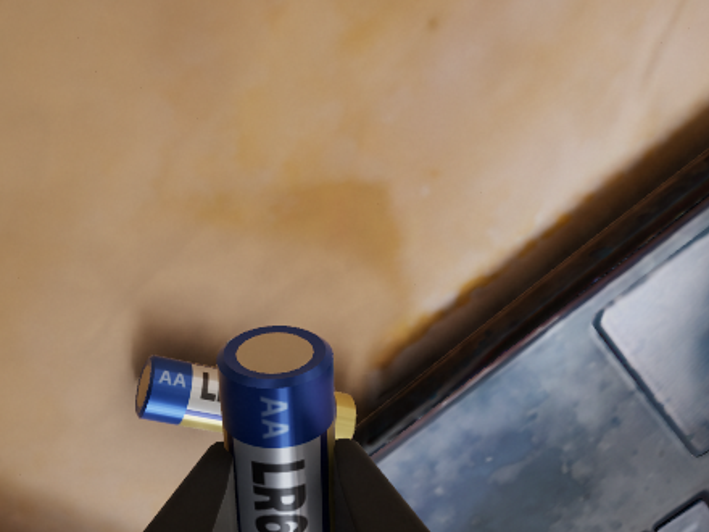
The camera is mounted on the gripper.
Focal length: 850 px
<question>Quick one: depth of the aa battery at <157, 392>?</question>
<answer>About 18.0cm.</answer>
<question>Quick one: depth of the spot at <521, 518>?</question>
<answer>About 22.6cm.</answer>
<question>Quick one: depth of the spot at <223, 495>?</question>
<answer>About 9.1cm.</answer>
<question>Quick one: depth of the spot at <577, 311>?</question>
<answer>About 19.8cm.</answer>
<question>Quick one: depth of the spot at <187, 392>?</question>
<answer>About 18.3cm.</answer>
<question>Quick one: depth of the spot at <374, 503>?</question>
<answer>About 8.9cm.</answer>
